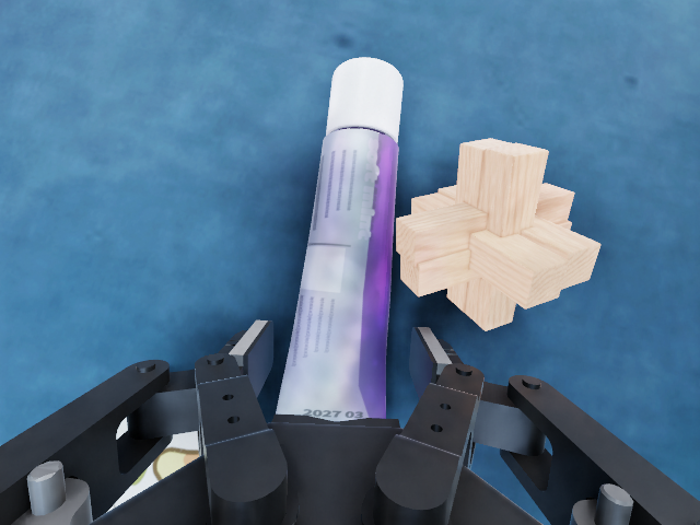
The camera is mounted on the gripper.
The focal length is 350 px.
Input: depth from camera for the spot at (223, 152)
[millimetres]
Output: About 175 mm.
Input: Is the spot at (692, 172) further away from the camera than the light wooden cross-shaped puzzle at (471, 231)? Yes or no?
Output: Yes.
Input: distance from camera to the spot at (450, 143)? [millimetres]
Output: About 176 mm.
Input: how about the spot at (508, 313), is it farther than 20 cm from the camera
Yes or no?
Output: No.
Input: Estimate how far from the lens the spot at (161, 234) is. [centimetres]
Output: About 16.9 cm.
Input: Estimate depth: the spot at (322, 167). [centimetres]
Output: About 14.9 cm.
